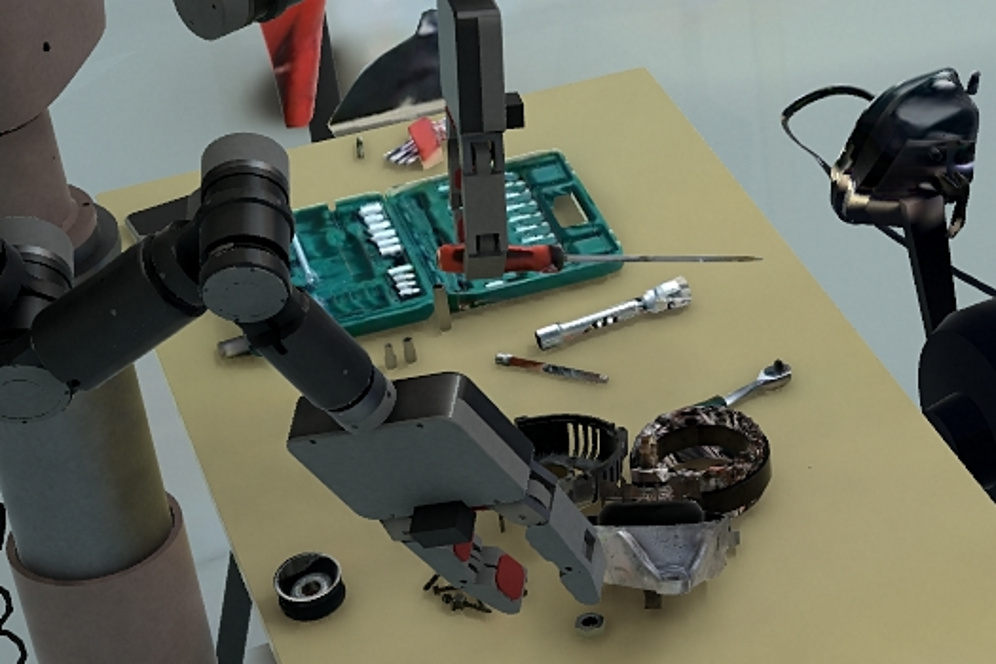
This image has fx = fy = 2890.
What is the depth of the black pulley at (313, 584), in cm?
252.9
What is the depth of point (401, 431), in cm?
200.0
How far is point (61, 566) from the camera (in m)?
2.500
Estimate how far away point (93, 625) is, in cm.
252.3
